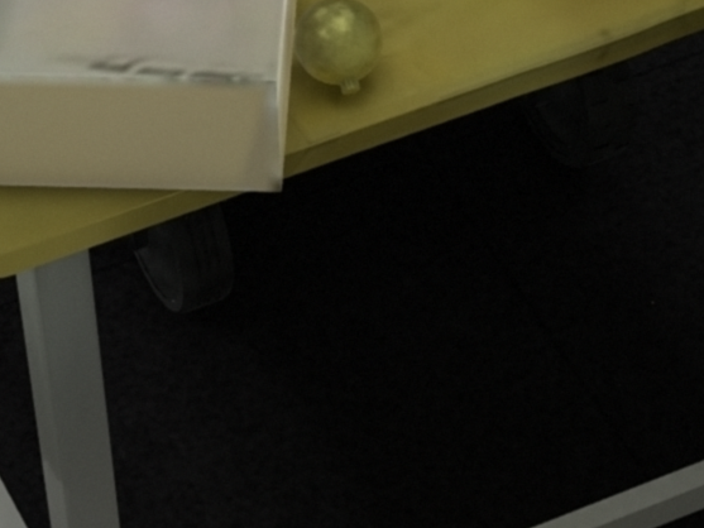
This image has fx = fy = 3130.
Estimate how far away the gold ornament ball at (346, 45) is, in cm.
172.3
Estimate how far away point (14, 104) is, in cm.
165.8
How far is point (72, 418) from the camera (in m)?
1.881
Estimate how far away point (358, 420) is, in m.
2.523
